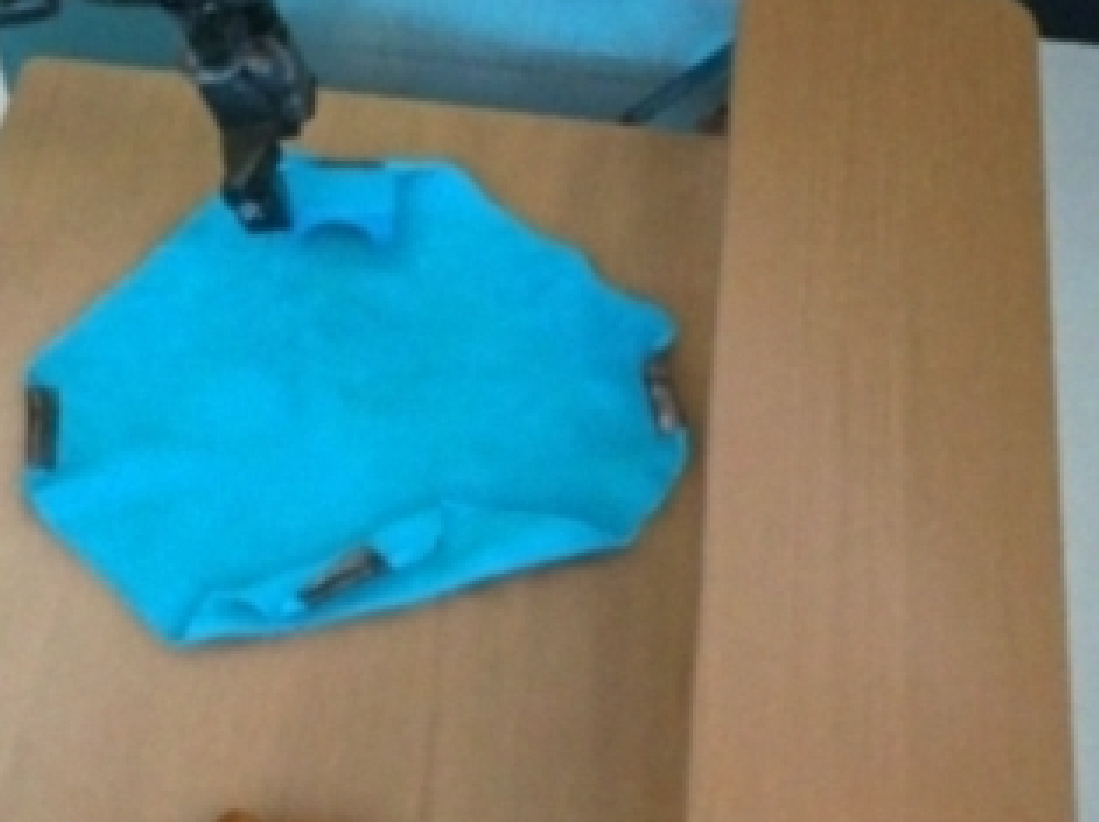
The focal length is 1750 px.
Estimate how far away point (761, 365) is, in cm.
75.7
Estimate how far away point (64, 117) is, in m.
1.006
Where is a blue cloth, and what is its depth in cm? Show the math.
Location: (495, 344)
Edge pixels: (28, 451), (654, 306)
Size in the image = √((654 − 28)² + (451 − 306)²) = 643 px
True size ≈ 33.5 cm
Depth = focal length × true size / size in the image = 1750 × 33.5 / 643 = 91.2 cm
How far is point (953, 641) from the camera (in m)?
0.689
